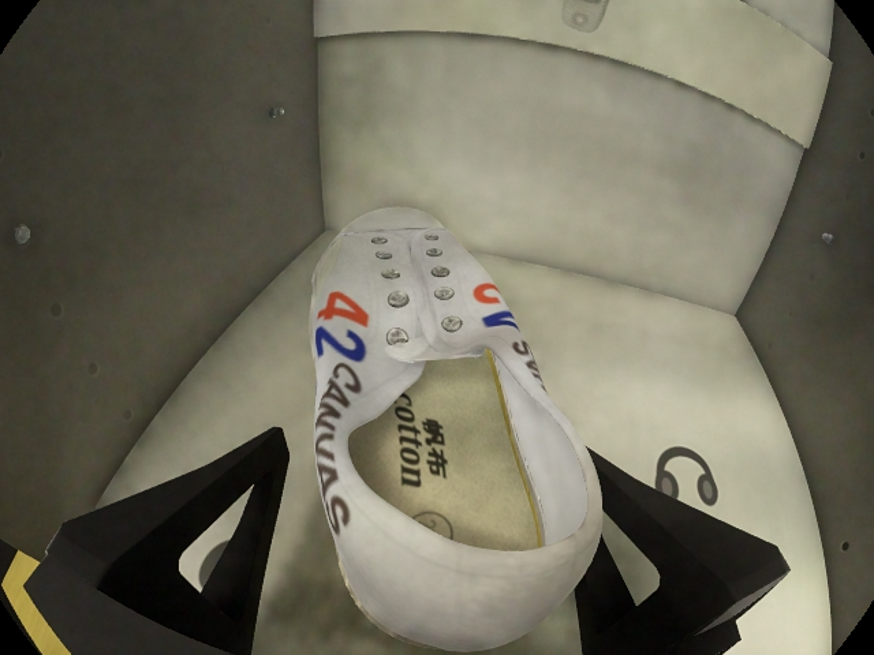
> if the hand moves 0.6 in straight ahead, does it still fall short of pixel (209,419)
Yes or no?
yes
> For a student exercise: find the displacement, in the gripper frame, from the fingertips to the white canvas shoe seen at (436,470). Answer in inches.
0.2 right, 0.6 down and 0.2 forward
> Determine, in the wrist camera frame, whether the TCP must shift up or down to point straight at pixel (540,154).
up
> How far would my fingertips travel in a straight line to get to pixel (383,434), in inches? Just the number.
1.0
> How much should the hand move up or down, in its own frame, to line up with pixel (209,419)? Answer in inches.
0.7 down
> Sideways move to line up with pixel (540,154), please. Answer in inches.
2.9 right
